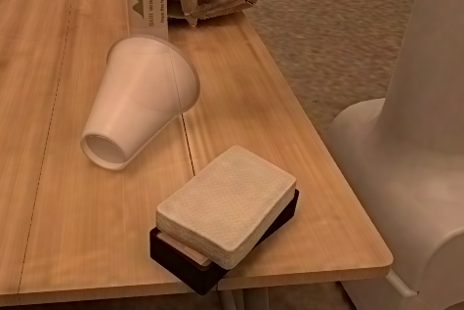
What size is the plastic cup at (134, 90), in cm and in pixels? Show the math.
Physical span ~ 13.8 cm
Edge pixels: (81, 138), (180, 50)
Apparent span = sqrt((180 - 81)**2 + (138 - 50)**2) = 132 px
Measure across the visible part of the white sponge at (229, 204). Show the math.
Physical span ~ 7.4 cm
Edge pixels: (194, 176), (263, 233)
Apparent span = sqrt((263 - 194)**2 + (233 - 176)**2) = 89 px
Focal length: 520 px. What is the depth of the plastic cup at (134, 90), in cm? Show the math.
Depth = focal length * physical span / apparent span = 520 * 13.8 / 132 = 54.4 cm
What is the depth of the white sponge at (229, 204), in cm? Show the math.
Depth = focal length * physical span / apparent span = 520 * 7.4 / 89 = 43.2 cm
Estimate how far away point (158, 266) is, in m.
0.413
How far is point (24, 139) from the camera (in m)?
0.566
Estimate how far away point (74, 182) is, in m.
0.503
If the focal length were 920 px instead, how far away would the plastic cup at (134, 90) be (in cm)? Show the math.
Depth = focal length * physical span / apparent span = 920 * 13.8 / 132 = 96.2 cm
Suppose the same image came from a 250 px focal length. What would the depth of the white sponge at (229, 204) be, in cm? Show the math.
Depth = focal length * physical span / apparent span = 250 * 7.4 / 89 = 20.8 cm
